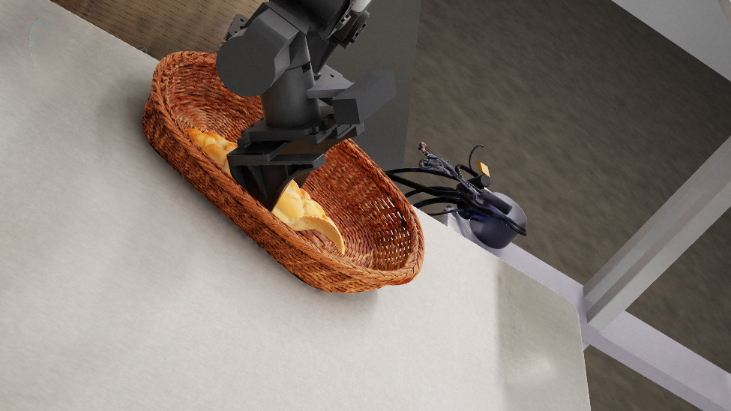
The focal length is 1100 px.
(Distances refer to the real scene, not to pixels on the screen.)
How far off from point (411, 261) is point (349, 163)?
0.168 meters

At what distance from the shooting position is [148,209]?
3.510 feet

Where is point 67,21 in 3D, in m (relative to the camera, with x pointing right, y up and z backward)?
(-0.333, 0.206, -1.230)

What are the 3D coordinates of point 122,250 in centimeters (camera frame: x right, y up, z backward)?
(-22.2, -4.1, -100.5)

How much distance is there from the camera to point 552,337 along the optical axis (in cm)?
133.1

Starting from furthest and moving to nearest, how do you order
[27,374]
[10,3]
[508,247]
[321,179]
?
1. [508,247]
2. [321,179]
3. [10,3]
4. [27,374]

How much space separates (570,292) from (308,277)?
523mm

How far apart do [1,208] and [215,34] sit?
0.854 meters

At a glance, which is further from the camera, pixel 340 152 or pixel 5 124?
pixel 340 152

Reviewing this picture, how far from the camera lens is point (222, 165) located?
1.133m

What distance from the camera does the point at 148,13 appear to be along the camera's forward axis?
175.2cm

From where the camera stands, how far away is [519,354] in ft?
4.140

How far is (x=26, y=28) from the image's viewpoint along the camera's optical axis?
1.175 meters

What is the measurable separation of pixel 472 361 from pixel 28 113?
53.0cm

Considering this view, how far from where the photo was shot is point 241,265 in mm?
1089

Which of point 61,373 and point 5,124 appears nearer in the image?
point 61,373

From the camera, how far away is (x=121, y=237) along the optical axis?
3.337 feet

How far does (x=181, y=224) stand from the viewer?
108.2 centimetres

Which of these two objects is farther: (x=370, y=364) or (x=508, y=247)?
(x=508, y=247)

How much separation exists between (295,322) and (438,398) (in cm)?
16.9

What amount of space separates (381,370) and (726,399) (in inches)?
26.49

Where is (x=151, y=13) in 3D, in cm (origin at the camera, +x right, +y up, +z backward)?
(-34.1, 30.5, -175.0)

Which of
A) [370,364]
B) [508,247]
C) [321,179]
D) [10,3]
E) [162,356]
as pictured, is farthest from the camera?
[508,247]
